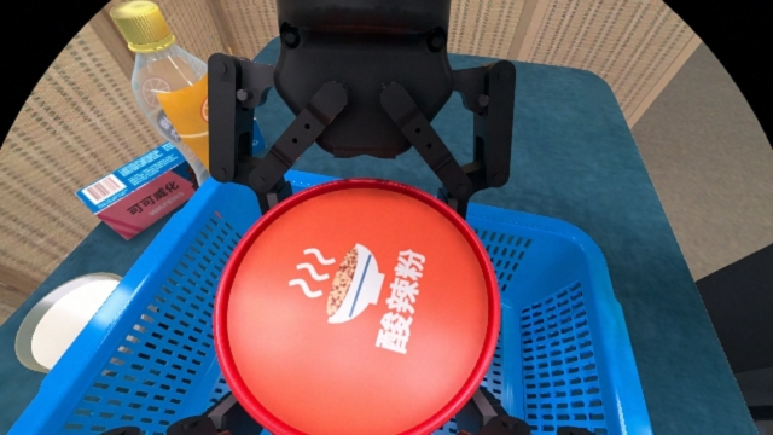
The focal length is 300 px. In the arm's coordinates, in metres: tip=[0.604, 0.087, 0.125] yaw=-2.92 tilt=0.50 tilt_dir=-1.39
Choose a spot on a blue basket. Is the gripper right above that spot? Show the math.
Blue basket: pixel (52, 411)
Going straight down, the gripper lands at: (366, 405)
Error right in the picture ≈ -0.180 m
Error up in the picture ≈ -0.006 m
Picture right, in the arm's axes = (cos(yaw), sin(yaw)) = (cos(-2.92), sin(-2.92)) = (-0.976, -0.220)
Picture up, in the arm's axes = (-sin(yaw), cos(yaw)) = (0.220, -0.976)
Move = error right · picture right + error up · picture up = -0.180 · (-0.976, -0.220) + (-0.006) · (0.220, -0.976) = (0.174, 0.045) m
Target = tip + move = (0.604, 0.087) + (0.174, 0.045) = (0.778, 0.132) m
Distance to move = √(0.174² + 0.045²) = 0.180 m
Lined up (within 0.02 m)? 0.180 ≥ 0.02, so no
